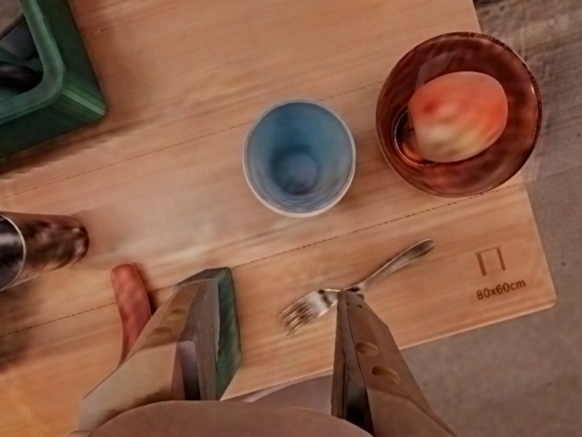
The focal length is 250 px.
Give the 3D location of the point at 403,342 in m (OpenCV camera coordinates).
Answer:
(0.129, 0.143, 0.294)

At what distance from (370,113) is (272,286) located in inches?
8.92

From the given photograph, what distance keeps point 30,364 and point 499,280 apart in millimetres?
552

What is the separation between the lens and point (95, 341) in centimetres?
28.5

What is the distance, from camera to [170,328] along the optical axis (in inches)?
2.85

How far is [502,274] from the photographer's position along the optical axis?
29.5cm

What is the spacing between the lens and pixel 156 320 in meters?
0.08

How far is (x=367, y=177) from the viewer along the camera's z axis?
0.951 feet

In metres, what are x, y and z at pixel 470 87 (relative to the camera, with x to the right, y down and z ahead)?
(0.144, -0.105, 0.207)

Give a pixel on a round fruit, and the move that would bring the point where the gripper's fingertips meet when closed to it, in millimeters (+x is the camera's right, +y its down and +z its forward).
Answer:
(471, 124), offset (155, -128, 49)

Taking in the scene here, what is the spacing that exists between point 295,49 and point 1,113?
0.921 ft

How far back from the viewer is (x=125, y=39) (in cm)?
28.1

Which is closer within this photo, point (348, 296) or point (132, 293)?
point (348, 296)

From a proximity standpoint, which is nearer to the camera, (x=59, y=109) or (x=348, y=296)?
(x=348, y=296)

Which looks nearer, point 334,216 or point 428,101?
point 428,101

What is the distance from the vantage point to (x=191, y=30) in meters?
0.28

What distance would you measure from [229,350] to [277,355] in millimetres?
63

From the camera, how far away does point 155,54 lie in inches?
11.09

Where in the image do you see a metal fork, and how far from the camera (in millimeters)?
(326, 296), 288 millimeters
